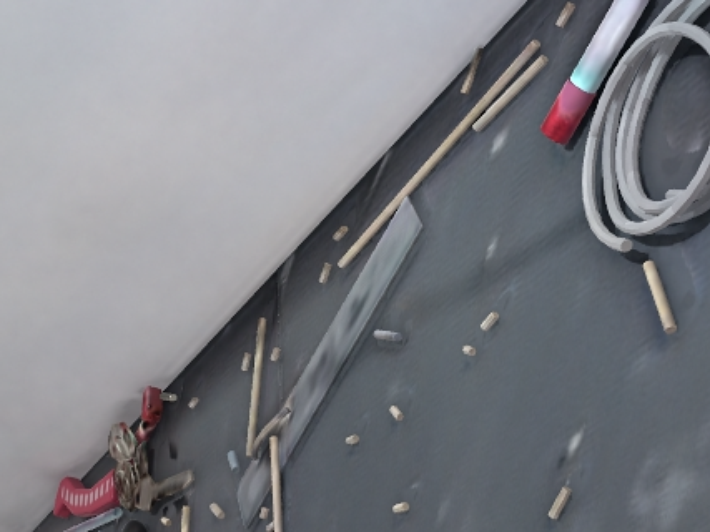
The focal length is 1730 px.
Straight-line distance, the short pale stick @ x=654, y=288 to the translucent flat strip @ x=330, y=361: 28.5 cm.
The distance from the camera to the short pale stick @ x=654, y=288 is 71.6 cm.
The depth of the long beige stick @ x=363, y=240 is 96.0 cm.
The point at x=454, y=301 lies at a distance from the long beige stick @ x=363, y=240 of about 11.0 cm.
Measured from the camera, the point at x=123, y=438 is 116.0 cm away.
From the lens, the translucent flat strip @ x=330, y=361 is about 96.2 cm away.
